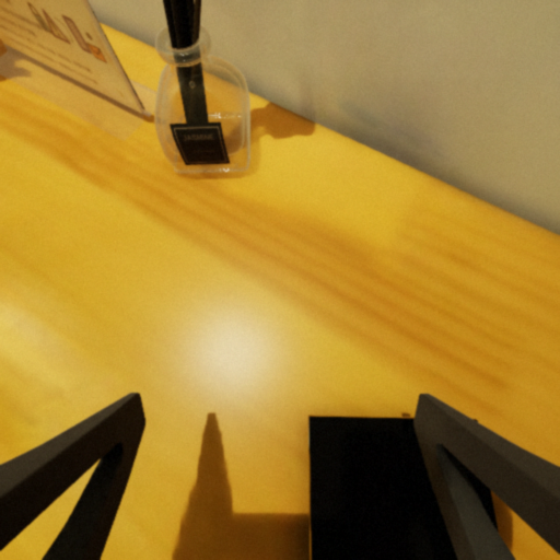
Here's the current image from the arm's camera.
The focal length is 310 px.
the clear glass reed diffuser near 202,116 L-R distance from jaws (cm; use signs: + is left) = 4.3
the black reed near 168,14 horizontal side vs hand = left
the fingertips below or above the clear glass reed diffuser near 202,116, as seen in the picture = below
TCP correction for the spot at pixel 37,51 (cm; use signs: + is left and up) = (18.4, 15.1)
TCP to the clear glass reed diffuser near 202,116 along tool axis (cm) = 11.3
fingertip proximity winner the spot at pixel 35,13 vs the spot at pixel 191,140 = spot at pixel 191,140
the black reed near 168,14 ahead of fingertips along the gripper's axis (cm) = 10.4
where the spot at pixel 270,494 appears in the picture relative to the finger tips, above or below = below
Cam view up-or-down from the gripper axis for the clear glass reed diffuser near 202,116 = up
